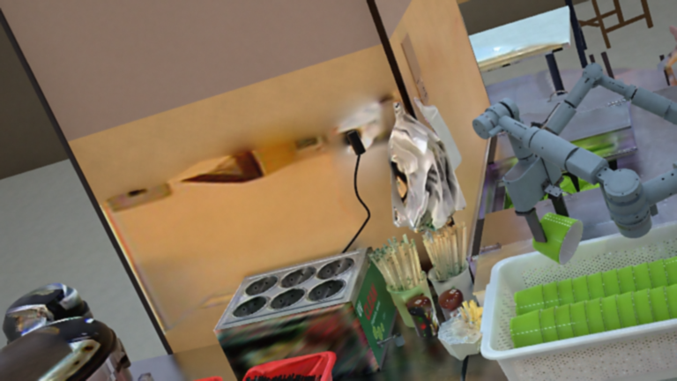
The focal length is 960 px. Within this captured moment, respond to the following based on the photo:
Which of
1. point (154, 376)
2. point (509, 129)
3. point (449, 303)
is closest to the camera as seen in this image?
point (509, 129)

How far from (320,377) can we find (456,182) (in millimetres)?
600

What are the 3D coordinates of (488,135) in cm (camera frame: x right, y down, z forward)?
(31.6, -11.6, 201.0)

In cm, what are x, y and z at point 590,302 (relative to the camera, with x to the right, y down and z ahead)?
(56.0, 25.0, 212.7)

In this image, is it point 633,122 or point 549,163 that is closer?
point 549,163

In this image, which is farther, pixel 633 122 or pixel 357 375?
pixel 633 122

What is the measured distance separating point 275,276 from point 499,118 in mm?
906

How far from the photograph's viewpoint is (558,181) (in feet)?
7.086

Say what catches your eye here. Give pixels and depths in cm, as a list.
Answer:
- green cup [560,226]: 214.5 cm
- brown lid jar [427,324]: 246.8 cm
- wrapped chopsticks [397,265]: 252.6 cm

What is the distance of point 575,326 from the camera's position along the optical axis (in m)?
2.108

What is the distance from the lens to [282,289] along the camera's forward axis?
2555mm

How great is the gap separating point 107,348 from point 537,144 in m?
1.245

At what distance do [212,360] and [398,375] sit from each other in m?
0.683

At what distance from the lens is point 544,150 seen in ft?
6.257

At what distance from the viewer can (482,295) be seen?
2404 mm

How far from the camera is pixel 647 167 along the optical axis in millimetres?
2895

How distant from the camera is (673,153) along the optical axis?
2.912m

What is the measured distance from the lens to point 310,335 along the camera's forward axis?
242.3 cm
